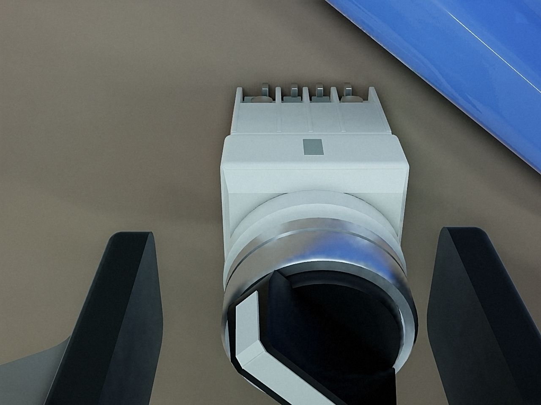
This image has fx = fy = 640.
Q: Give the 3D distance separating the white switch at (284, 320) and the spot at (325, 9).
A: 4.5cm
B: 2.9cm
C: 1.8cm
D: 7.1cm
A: D: 7.1cm
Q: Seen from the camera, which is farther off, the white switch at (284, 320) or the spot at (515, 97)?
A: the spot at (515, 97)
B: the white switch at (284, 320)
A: A: the spot at (515, 97)
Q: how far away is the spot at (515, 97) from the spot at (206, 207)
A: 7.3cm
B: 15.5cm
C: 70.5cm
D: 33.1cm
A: A: 7.3cm
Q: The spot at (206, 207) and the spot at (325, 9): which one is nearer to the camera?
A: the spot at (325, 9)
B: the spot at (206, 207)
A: A: the spot at (325, 9)
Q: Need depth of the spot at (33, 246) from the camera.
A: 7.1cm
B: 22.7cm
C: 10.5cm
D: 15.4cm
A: D: 15.4cm
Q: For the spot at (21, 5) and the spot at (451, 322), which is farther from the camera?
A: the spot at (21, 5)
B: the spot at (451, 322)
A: A: the spot at (21, 5)
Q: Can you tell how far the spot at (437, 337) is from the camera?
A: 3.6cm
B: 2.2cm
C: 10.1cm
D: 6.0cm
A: C: 10.1cm
